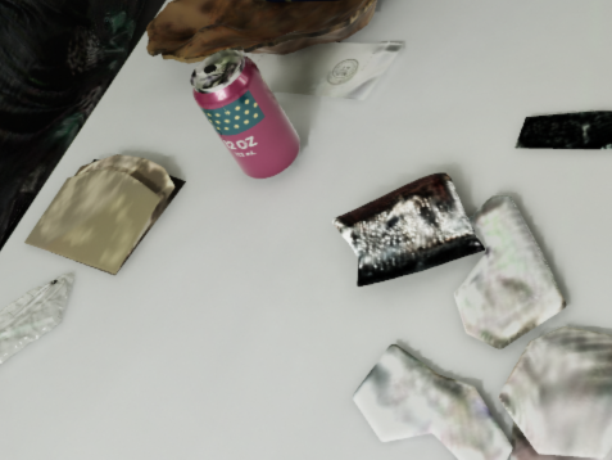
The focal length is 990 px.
**narrower than 10 cm, the pink soda can at (226, 106)?
A. Yes
B. No**
A.

**Planning a pinch grasp: is the dark small packet at (422, 237) narrower than the 4 cm finger gap?
A. No
B. Yes**
A.

**Find which of the white sachet at (434, 397) and the pink soda can at (226, 106) lies farther from the camera.
A. the white sachet
B. the pink soda can**
B.

**What is the longest dimension of the pink soda can at (226, 106)?
A. 6 cm
B. 9 cm
C. 20 cm
D. 13 cm**
D.

